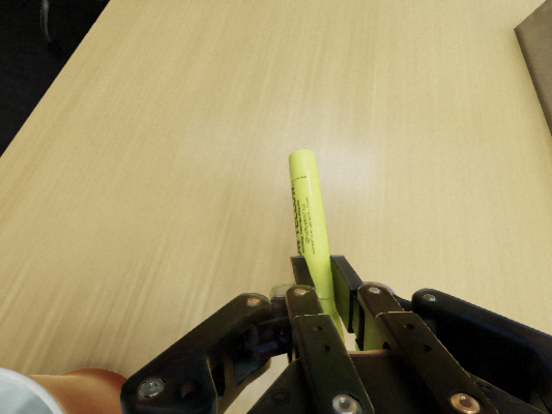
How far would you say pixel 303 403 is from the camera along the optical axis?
0.08 metres

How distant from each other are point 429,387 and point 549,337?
0.05 m

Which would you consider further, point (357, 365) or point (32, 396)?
point (32, 396)

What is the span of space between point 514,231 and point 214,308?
0.23 meters

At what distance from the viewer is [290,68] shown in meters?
0.32

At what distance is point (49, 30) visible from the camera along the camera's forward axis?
1421 millimetres

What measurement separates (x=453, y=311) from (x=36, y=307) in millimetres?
236

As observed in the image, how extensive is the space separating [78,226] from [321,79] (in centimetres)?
24.8

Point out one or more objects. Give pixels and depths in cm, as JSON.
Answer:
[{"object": "yellow marker", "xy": [301, 193], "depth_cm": 18.5}]

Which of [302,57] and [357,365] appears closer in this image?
[357,365]

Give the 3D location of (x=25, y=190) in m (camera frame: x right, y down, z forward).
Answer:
(-0.195, -0.012, 0.239)

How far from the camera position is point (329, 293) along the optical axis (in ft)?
0.52

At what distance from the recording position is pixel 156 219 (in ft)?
0.77

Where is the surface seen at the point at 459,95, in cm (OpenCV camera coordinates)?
(17.1, -10.5, 31.3)

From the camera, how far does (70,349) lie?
193 mm

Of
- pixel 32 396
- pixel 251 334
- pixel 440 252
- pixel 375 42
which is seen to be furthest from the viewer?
pixel 375 42

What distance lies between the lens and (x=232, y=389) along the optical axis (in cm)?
10.5

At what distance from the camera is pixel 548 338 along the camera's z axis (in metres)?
0.10
